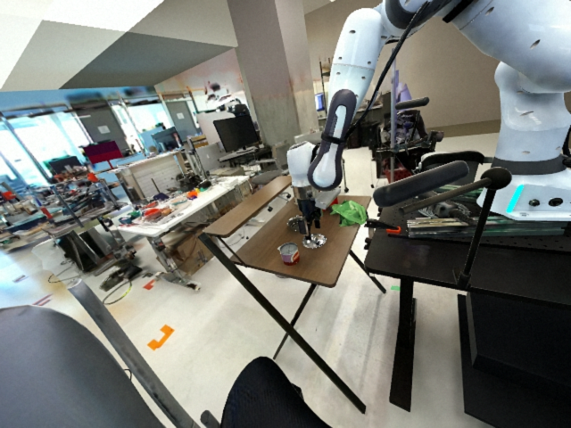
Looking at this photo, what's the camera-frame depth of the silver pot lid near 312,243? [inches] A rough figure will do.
approx. 33 inches
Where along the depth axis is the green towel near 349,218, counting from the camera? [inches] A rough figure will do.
approx. 35 inches
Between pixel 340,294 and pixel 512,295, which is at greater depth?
pixel 340,294
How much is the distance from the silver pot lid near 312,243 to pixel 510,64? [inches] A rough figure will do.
approx. 27 inches
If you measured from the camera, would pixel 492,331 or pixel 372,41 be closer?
pixel 372,41
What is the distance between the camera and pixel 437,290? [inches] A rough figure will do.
approx. 52 inches
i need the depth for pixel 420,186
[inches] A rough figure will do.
approx. 11 inches
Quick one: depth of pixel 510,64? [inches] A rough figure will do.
approx. 17 inches
